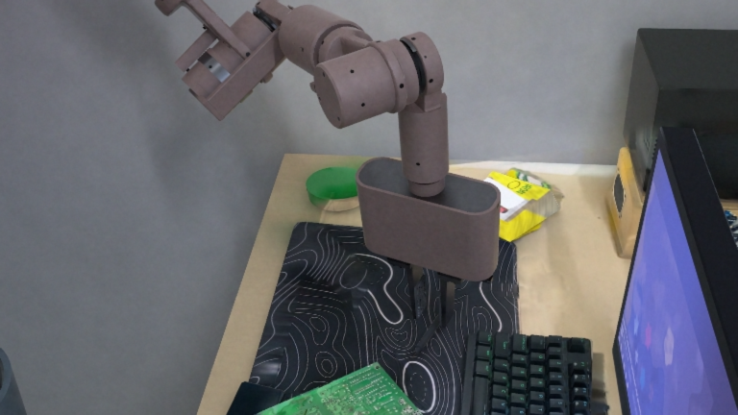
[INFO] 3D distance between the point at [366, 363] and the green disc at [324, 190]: 0.339 m
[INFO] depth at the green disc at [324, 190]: 1.290 m
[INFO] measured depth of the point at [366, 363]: 1.021 m
